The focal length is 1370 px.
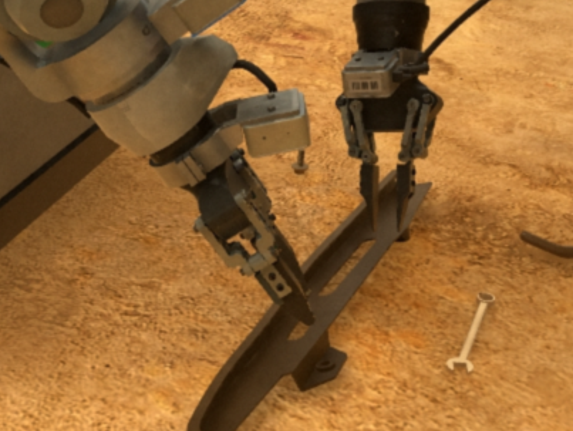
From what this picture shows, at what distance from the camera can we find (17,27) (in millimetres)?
846

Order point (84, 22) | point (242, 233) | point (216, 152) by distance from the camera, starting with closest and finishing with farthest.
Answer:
point (84, 22)
point (216, 152)
point (242, 233)

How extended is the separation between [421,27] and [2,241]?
41.1cm

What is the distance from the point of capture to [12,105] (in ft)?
3.808

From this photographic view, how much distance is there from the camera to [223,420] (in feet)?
3.473

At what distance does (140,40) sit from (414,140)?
1.397ft

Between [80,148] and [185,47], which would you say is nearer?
[185,47]

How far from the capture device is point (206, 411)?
3.410 feet

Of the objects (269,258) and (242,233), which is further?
(242,233)

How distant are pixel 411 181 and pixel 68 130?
0.326 meters

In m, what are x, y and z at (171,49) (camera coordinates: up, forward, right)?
(0.107, 0.884, -0.074)

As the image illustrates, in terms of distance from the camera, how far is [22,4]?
0.813m

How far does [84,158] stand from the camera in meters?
1.323

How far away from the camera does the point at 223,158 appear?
89.3cm

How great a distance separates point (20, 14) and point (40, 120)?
0.408 meters

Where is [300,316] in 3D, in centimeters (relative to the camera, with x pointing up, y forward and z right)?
(-7.0, 95.2, 1.0)

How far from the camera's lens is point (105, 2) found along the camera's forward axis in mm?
834

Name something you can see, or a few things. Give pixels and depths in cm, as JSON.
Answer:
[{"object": "chain guard", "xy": [253, 380], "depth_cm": 111.4}, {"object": "silver wrench", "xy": [472, 330], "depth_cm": 123.2}]
